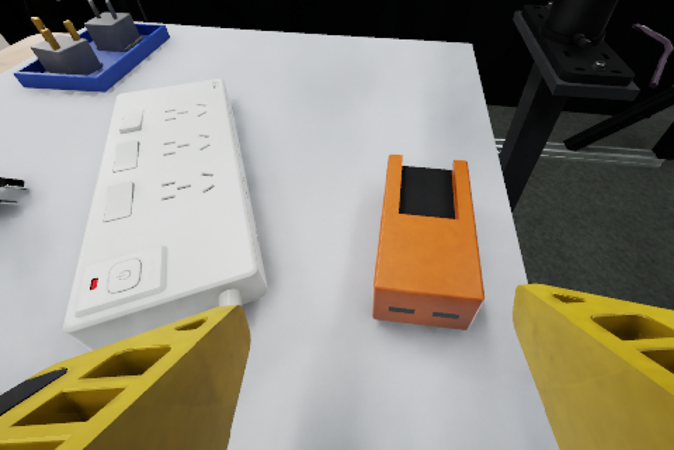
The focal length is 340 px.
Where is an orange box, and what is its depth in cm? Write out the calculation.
Position in the image: (445, 239)
Edges: (379, 236), (478, 247)
Span in the image = √((478 - 379)² + (247 - 236)²) = 100 px
Physical span ≈ 5.1 cm
Distance from the camera = focal length · physical span / span in the image = 340 · 5.1 / 100 = 17.3 cm
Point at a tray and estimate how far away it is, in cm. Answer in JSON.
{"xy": [155, 35], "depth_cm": 39.9}
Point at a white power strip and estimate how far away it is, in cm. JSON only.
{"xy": [145, 269], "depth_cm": 17.1}
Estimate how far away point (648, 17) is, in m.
1.153
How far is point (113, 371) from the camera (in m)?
0.066
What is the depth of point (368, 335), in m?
0.179
